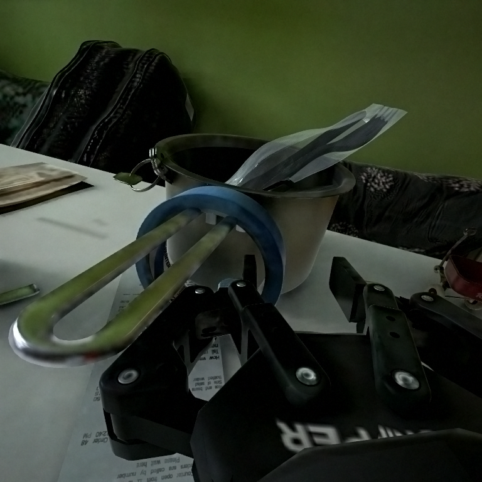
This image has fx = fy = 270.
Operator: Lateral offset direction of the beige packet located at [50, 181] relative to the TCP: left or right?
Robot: left
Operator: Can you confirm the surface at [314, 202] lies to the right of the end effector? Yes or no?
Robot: yes
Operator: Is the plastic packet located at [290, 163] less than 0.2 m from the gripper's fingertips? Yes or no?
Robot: yes
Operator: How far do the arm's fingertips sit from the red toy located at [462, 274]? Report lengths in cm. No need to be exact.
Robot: approximately 22 cm
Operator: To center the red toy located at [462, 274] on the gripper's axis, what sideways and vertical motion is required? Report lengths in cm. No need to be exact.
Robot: 19 cm right, 5 cm down
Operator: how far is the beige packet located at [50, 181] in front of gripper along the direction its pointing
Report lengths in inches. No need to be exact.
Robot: approximately 8 in
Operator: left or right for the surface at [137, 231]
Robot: left
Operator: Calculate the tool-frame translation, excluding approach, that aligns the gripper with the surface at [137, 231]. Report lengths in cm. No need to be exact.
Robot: 15 cm left, 2 cm down
